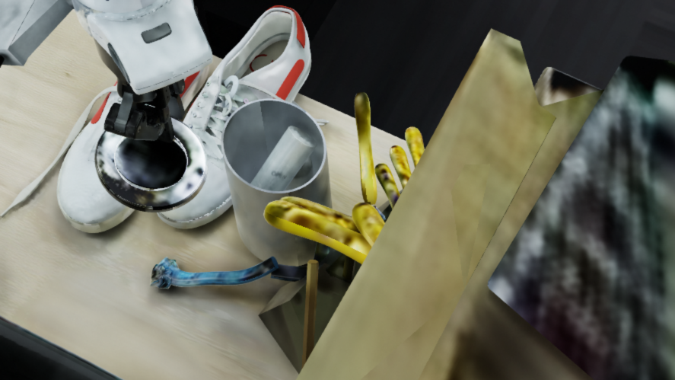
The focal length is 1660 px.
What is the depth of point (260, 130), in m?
1.537
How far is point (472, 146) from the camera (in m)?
1.260
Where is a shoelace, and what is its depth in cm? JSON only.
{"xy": [33, 187], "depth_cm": 161.7}
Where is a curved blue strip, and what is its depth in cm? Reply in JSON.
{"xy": [170, 269], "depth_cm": 156.2}
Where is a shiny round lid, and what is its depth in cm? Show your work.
Location: (158, 154)
Opposite edges: (98, 179), (206, 155)
Apparent size = √((206 - 98)² + (179 - 155)²) = 111 px
True size ≈ 9.2 cm
Distance from the camera = focal length · true size / apparent size = 1660 · 9.2 / 111 = 137.6 cm
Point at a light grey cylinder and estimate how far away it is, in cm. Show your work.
Location: (285, 155)
Opposite edges: (271, 153), (297, 172)
Apparent size = √((297 - 271)² + (172 - 153)²) = 32 px
True size ≈ 3.0 cm
Distance from the camera = focal length · true size / apparent size = 1660 · 3.0 / 32 = 155.6 cm
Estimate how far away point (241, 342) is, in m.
1.548
